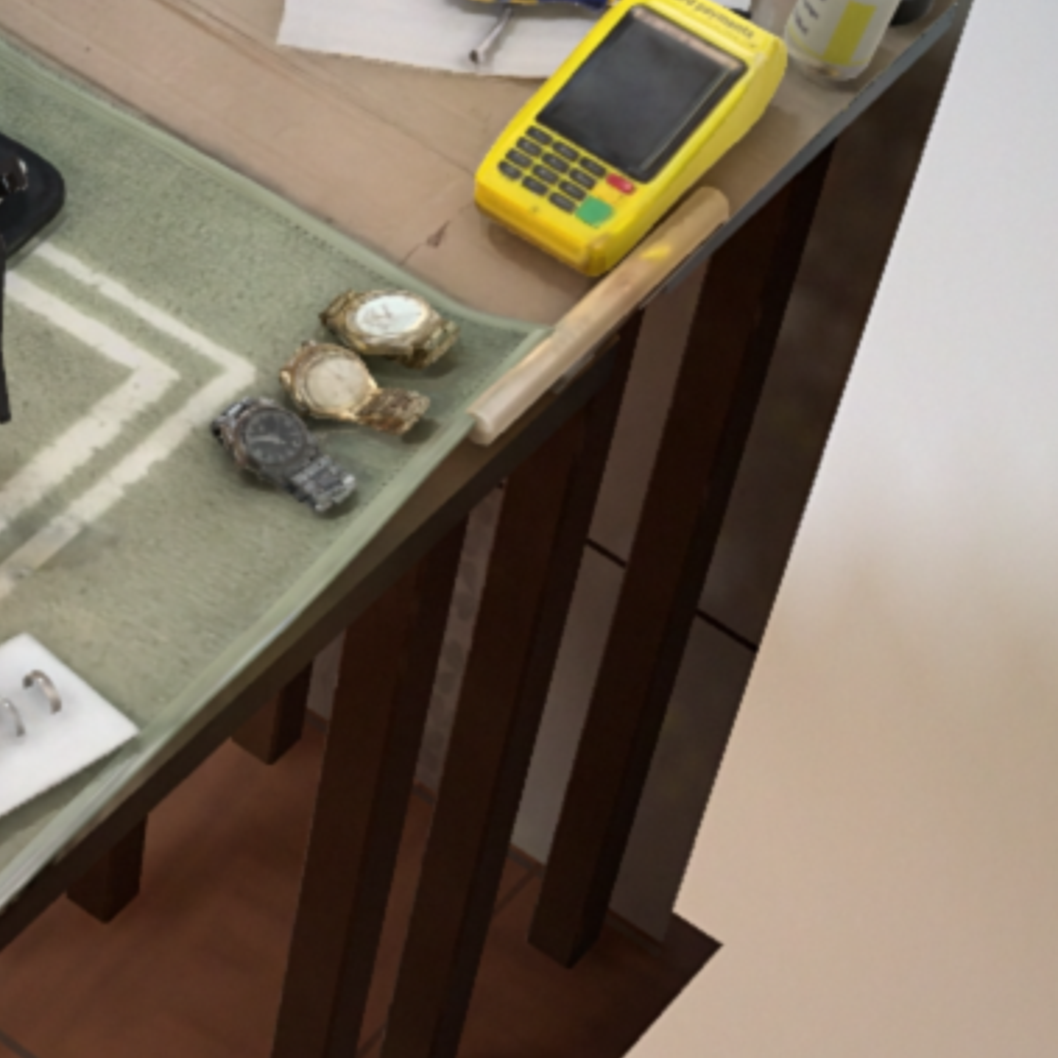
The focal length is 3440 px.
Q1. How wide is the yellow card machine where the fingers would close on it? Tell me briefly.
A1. The yellow card machine: about 0.09 m.

